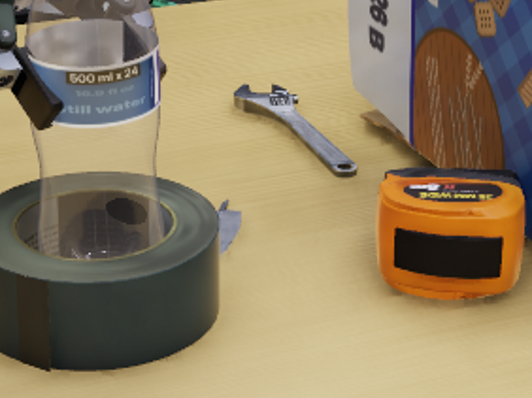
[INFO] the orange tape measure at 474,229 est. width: 8 cm
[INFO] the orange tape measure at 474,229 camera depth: 90 cm
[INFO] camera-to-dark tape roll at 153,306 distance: 84 cm
